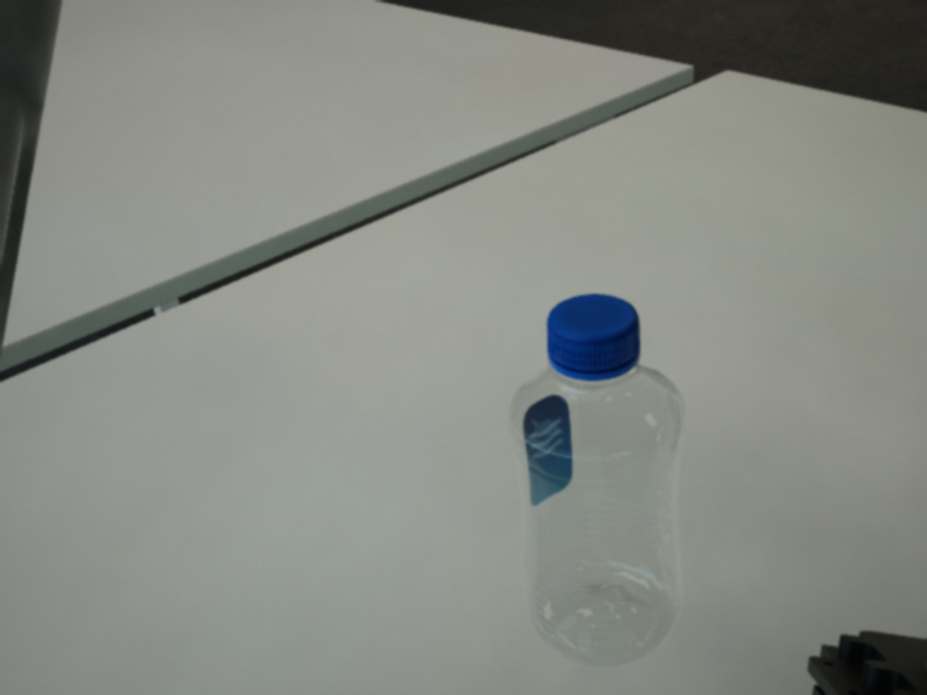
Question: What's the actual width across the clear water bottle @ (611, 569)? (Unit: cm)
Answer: The width of the clear water bottle @ (611, 569) is 5.7 centimeters.

